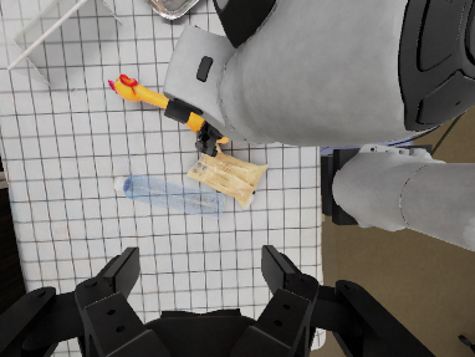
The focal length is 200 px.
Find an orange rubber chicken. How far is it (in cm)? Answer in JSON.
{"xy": [141, 92], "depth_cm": 37.1}
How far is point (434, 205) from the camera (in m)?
0.25
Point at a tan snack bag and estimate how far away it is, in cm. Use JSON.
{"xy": [239, 176], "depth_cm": 41.2}
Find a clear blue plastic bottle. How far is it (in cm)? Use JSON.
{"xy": [204, 198], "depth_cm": 39.5}
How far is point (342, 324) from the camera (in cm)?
8.7
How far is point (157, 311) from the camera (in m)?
0.47
